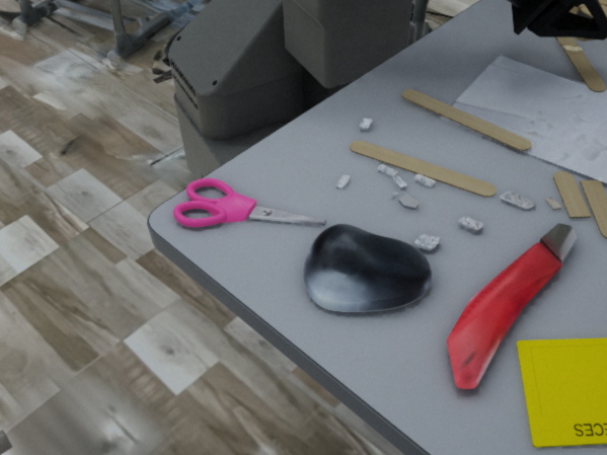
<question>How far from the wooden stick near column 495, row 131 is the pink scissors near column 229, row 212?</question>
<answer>11.2 inches.</answer>
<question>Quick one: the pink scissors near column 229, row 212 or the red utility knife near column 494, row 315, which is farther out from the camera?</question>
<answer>The pink scissors.</answer>
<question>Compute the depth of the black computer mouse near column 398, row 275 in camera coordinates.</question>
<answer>20.9 inches.</answer>
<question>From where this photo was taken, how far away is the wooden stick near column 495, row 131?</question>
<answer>26.9 inches.</answer>
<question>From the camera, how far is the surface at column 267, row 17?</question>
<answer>48.2 inches.</answer>
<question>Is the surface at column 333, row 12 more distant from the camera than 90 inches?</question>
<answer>No.</answer>
